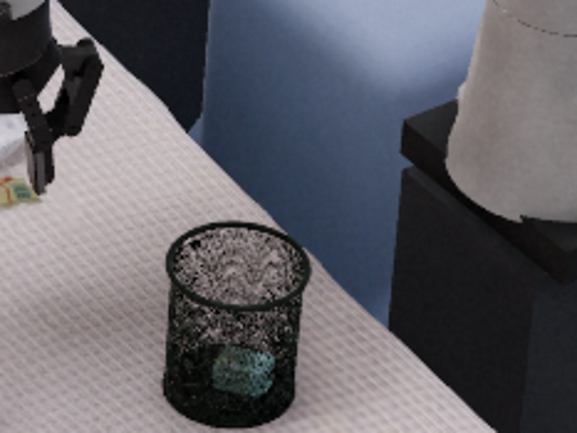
What distance is the black mesh pen holder at pixel (224, 407) from the camera at, in cm? No need to be exact. approx. 450 cm
depth of point (518, 411)
(in cm) No need to be exact. approx. 473 cm
Give me the range from the camera to point (511, 127). (in cm) No need to be exact. approx. 465 cm
What distance separates point (82, 11) from the camera, in cm? No need to be exact. approx. 503 cm
what is distance of point (243, 409) to the camera
(in cm) No need to be exact. approx. 452 cm
need distance the black mesh pen holder at pixel (224, 407) to point (511, 127)
(in cm) No need to be exact. approx. 29 cm
How far away does point (256, 273) sit from the point where this was shot, in cm? No need to be exact. approx. 454 cm
